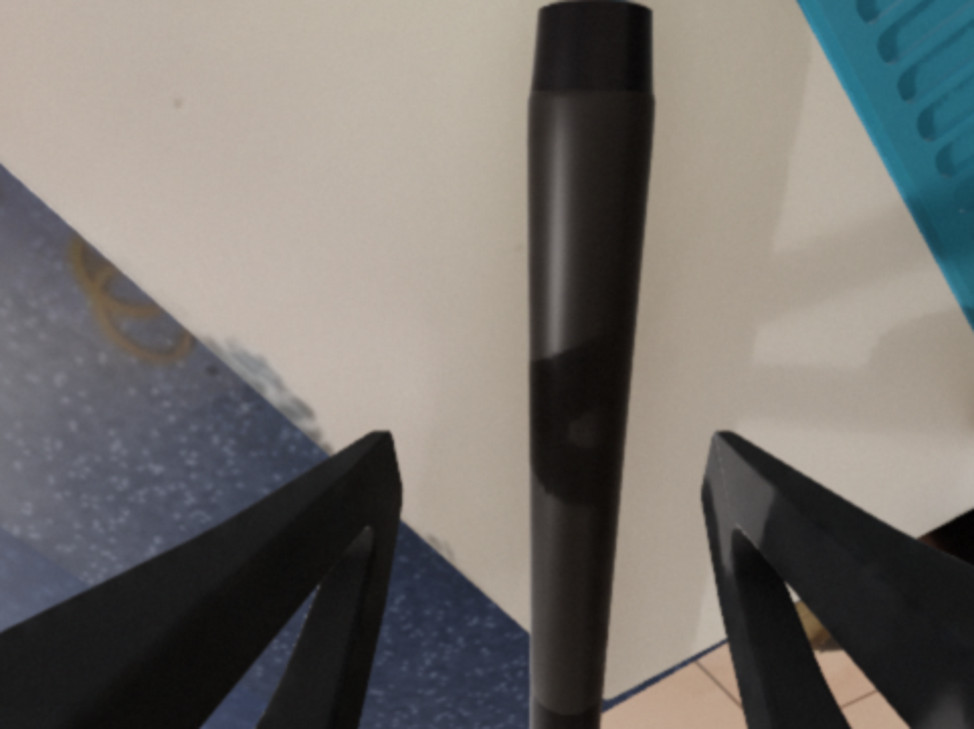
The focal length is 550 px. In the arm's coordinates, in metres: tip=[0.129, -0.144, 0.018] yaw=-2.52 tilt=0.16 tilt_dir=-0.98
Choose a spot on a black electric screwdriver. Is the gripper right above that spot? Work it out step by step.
Black electric screwdriver: pixel (607, 73)
Spot straight below the gripper: (551, 452)
Error right in the picture ≈ 0.007 m
Error up in the picture ≈ 0.054 m
Picture right, in the arm's axes = (cos(yaw), sin(yaw)) = (cos(-2.52), sin(-2.52)) = (-0.813, -0.582)
Picture up, in the arm's axes = (-sin(yaw), cos(yaw)) = (0.582, -0.813)
Move = error right × picture right + error up × picture up = 0.007 × (-0.813, -0.582) + 0.054 × (0.582, -0.813) = (0.026, -0.048) m
Target = tip + move = (0.129, -0.144) + (0.026, -0.048) = (0.155, -0.192) m
Distance to move = √(0.026² + (-0.048)²) = 0.055 m
Lined up (within 0.02 m)? 0.055 ≥ 0.02, so no
